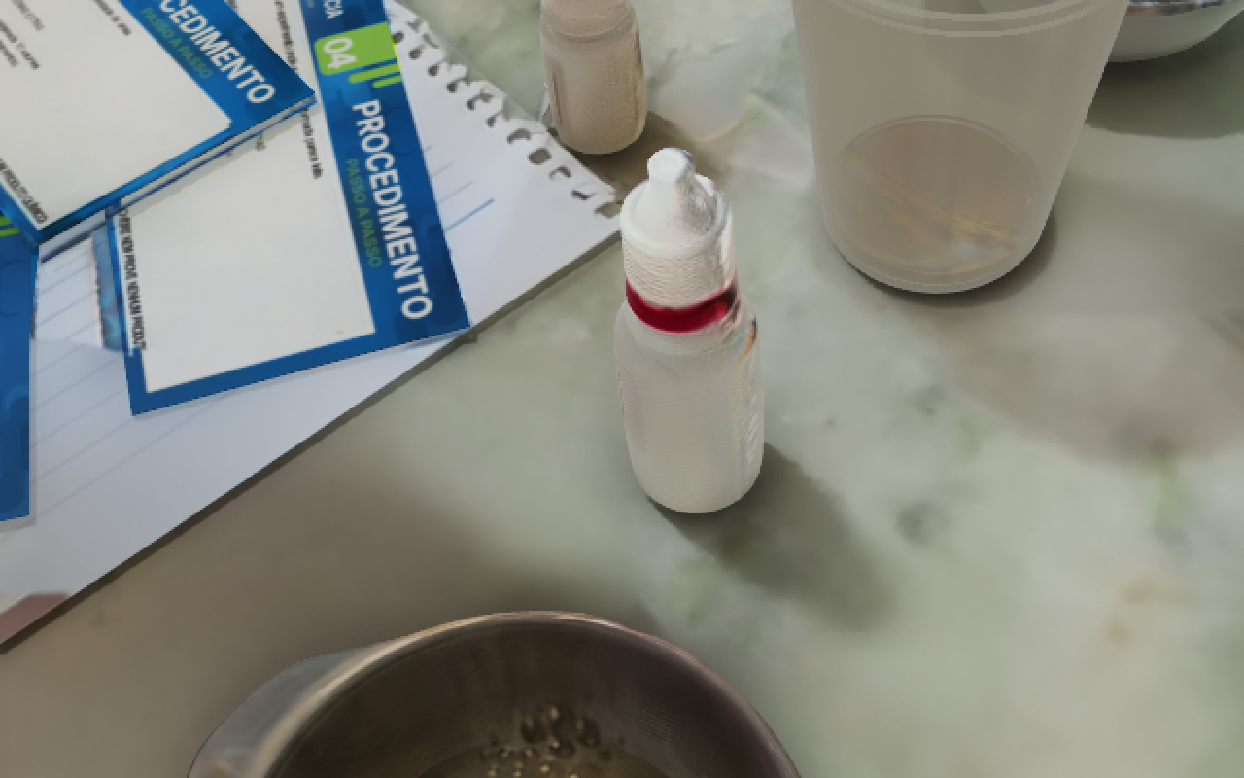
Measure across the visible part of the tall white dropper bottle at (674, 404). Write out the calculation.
True span ~ 2.6 cm
Edge pixels: (622, 410), (763, 395)
Apparent span = sqrt((763 - 622)**2 + (410 - 395)**2) = 142 px
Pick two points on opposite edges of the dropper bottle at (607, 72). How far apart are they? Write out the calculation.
True span ~ 2.1 cm
Edge pixels: (546, 80), (643, 68)
Apparent span = sqrt((643 - 546)**2 + (80 - 68)**2) = 98 px
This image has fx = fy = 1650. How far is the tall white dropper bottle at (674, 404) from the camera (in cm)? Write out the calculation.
Depth = focal length * true span / apparent span = 1650 * 2.6 / 142 = 30.2 cm
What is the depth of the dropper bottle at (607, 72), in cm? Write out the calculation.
Depth = focal length * true span / apparent span = 1650 * 2.1 / 98 = 35.4 cm
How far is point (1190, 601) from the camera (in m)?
0.299
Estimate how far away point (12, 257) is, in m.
0.368
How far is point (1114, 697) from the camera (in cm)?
29.0
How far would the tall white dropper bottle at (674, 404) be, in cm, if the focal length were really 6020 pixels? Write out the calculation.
Depth = focal length * true span / apparent span = 6020 * 2.6 / 142 = 110.2 cm
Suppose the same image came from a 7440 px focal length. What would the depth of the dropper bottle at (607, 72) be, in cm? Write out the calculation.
Depth = focal length * true span / apparent span = 7440 * 2.1 / 98 = 159.4 cm
